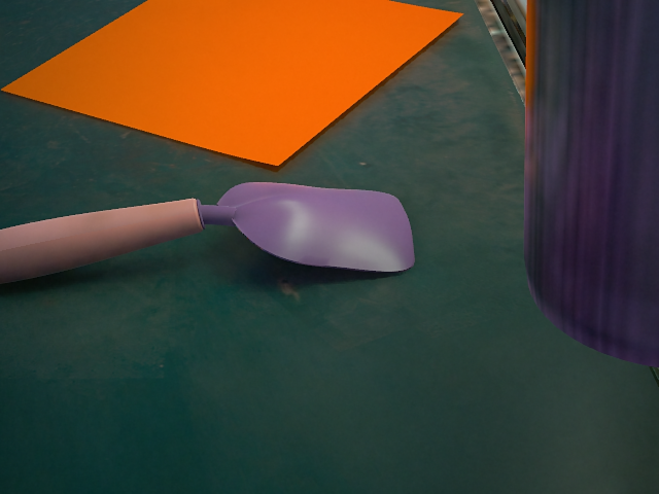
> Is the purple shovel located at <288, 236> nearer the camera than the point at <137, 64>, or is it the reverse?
The purple shovel located at <288, 236>.
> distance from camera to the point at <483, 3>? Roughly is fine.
Approx. 36 in.
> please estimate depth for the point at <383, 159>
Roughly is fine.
Approx. 28 in.
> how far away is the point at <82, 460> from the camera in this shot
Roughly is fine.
Approx. 22 in.
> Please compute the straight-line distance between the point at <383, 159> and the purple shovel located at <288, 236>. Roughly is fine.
Approx. 4 in.
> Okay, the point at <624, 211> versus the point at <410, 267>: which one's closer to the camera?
The point at <624, 211>.
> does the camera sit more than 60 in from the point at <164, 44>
No.
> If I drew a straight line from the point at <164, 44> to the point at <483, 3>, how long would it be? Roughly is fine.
Approx. 8 in.
